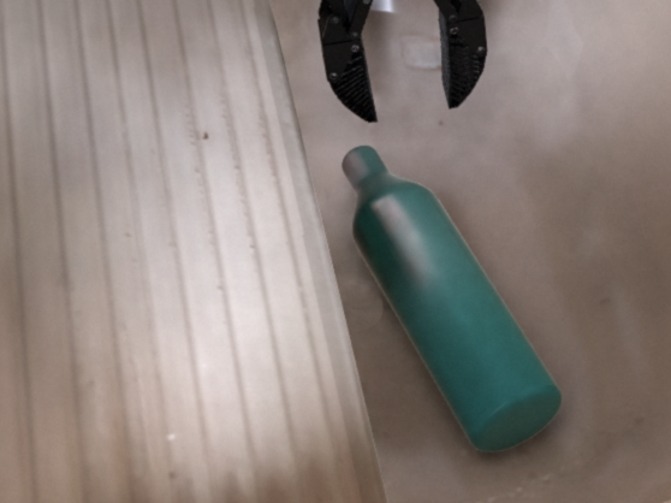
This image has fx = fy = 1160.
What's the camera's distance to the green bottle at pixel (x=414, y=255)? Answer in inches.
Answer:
29.0in.
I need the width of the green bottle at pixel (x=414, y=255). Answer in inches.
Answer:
2.5in.
